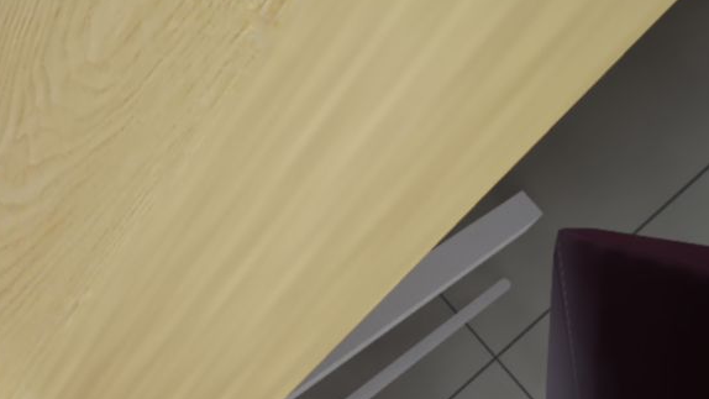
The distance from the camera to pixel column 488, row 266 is 1.49 m.
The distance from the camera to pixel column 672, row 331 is 0.04 m.
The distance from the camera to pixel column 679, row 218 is 1.30 m.
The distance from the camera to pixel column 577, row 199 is 1.38 m.
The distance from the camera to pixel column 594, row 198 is 1.36 m.
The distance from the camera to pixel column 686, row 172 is 1.28 m.
